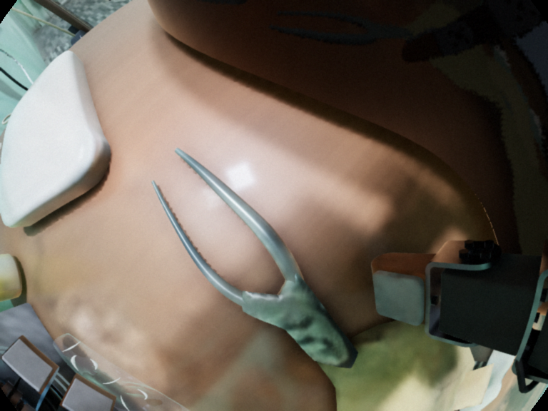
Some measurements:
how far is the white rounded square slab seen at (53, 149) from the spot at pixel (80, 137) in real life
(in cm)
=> 2.0
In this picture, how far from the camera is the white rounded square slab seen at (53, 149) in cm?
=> 8.2
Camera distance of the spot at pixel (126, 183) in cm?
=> 10.9
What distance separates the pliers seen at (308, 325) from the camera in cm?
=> 9.9
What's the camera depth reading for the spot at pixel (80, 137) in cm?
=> 8.8
